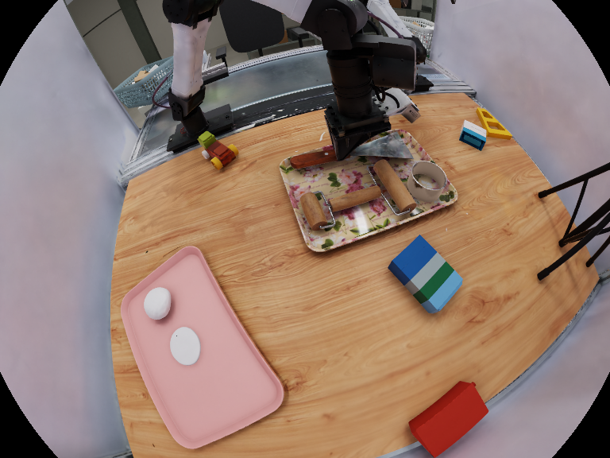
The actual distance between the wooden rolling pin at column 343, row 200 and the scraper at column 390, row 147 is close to 177 millimeters.
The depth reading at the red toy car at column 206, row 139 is 469 millimeters.
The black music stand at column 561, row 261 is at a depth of 223 millimeters.
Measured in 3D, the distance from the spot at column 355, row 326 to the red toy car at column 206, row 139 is 480 millimeters.
